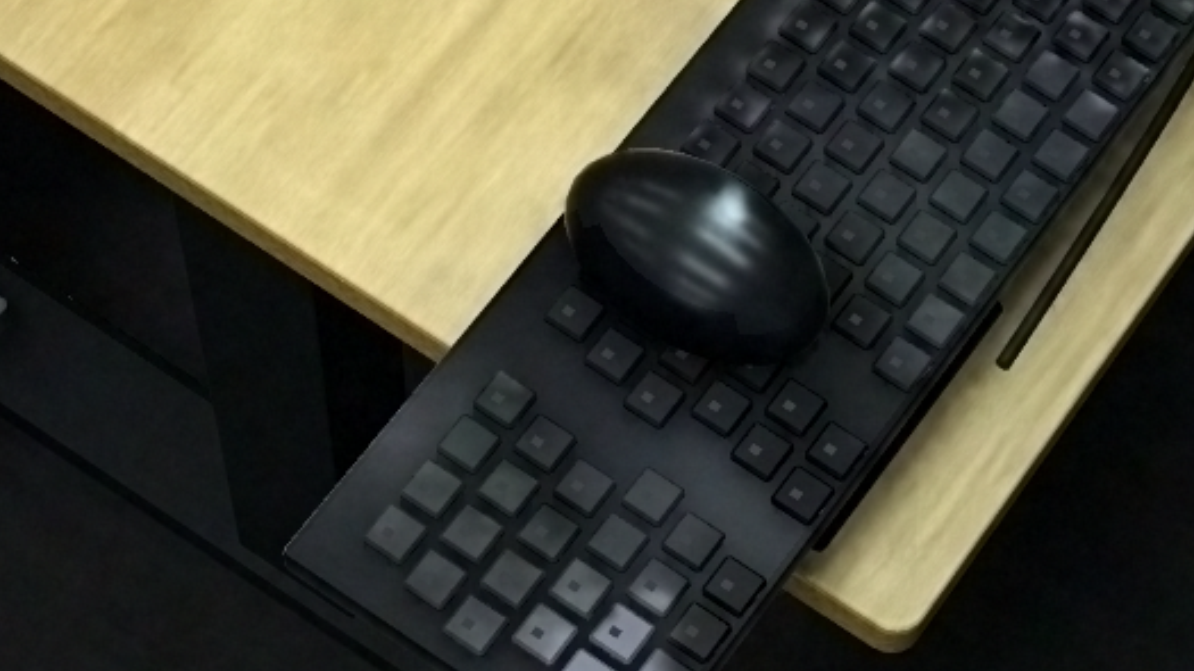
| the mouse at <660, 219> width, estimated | 5.8 cm. |
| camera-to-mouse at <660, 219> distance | 108.2 cm. |
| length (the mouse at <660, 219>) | 9.2 cm. |
